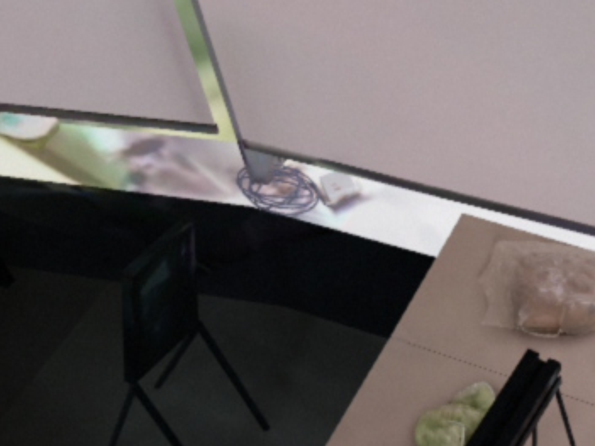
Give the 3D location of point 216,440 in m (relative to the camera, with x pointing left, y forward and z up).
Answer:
(0.237, 3.379, -0.642)

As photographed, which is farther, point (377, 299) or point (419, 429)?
point (377, 299)

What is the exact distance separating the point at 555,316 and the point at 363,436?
0.496 meters

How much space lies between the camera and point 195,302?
3.030 meters

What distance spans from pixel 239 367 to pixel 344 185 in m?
0.704

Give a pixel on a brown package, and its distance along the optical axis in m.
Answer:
(585, 290), 2.442 m

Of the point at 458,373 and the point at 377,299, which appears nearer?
the point at 458,373

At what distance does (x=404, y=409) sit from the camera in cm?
240.4

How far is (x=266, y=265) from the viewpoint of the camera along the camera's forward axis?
3.512 metres

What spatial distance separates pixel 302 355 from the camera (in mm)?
3518

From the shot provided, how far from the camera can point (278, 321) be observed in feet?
11.892

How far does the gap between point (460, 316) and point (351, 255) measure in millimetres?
744

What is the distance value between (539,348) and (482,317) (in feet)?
0.507

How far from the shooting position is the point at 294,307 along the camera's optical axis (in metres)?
3.634

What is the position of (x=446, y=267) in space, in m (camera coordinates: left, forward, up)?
(-0.354, 2.636, -0.106)

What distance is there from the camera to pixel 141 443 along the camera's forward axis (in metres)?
3.425

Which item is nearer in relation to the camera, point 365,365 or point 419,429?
point 419,429

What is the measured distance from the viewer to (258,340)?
359.2 cm
